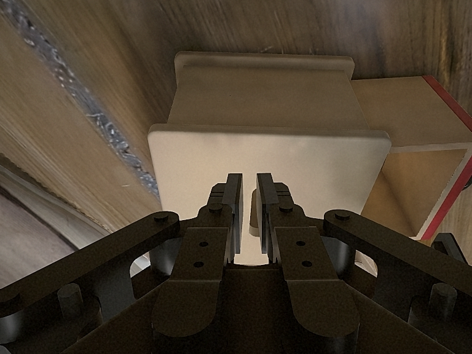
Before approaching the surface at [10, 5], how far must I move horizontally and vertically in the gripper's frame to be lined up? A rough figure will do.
left: 18 cm / up: 10 cm

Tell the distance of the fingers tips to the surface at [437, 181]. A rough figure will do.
18 cm

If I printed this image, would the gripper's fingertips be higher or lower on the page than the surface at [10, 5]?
lower

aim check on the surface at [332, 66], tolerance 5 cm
nope

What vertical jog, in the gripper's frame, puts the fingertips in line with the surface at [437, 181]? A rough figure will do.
down: 3 cm

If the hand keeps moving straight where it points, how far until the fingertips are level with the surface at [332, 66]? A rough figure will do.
15 cm

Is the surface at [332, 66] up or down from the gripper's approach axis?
up

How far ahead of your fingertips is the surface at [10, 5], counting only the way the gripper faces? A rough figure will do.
14 cm

